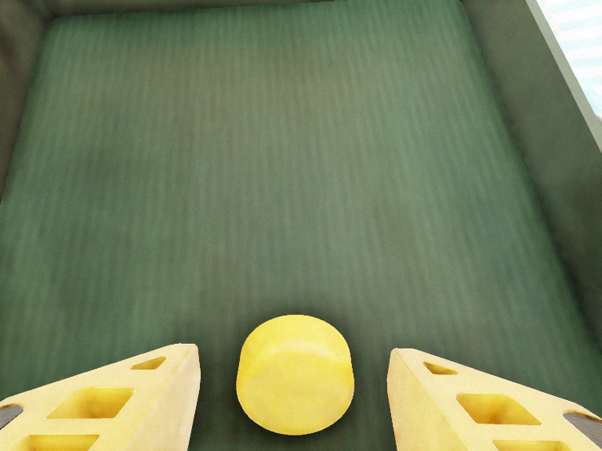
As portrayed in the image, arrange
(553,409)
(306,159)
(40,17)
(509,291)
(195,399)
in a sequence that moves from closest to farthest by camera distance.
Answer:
(553,409), (195,399), (509,291), (306,159), (40,17)

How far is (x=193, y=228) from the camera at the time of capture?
136mm

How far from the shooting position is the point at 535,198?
0.14m

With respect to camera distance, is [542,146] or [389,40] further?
[389,40]

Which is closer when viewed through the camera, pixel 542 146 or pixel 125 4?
pixel 542 146

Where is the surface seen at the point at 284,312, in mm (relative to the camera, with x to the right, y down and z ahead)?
(-5, 28, 124)

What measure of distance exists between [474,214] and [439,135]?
0.04 metres

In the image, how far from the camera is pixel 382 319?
123 millimetres

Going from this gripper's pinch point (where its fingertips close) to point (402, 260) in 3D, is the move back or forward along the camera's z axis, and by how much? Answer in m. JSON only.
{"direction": "forward", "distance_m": 0.036}

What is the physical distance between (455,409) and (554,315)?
0.08 m

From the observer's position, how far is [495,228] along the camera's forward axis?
13.7 cm

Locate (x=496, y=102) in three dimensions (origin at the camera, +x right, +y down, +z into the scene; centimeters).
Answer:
(8.1, -5.1, 16.1)

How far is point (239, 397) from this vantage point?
3.82 inches

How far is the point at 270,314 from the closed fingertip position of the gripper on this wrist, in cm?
3.0

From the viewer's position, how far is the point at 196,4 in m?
0.18

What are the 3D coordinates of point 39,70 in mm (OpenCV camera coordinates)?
(-112, -67, 166)

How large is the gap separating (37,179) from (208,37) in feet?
0.31

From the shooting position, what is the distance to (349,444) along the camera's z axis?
0.11 metres

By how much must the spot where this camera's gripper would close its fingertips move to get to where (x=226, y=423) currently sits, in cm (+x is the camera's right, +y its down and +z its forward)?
(-2.0, 2.3, 1.5)

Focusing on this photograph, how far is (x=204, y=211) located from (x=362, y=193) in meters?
0.06

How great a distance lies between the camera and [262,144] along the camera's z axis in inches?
5.94

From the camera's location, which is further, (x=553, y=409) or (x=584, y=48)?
(x=584, y=48)

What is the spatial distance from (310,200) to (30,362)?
0.10m

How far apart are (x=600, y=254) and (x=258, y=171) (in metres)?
0.12

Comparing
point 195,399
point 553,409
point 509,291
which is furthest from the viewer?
point 509,291

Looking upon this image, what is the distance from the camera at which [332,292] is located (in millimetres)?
127

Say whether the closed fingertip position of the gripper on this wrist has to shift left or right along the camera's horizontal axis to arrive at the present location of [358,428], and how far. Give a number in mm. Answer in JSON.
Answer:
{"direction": "right", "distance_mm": 18}
